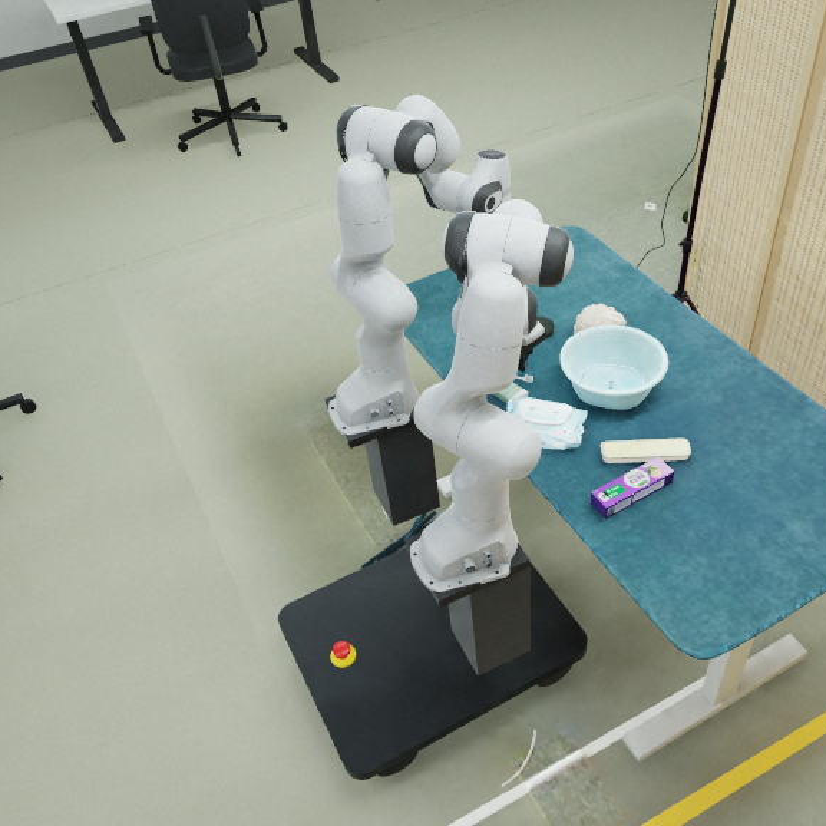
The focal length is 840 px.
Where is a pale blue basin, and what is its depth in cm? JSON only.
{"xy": [625, 374], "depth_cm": 210.4}
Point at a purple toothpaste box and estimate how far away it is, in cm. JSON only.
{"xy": [634, 486], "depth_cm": 179.5}
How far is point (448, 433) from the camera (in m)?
1.478
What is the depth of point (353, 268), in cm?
179.4
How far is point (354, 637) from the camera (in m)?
2.310
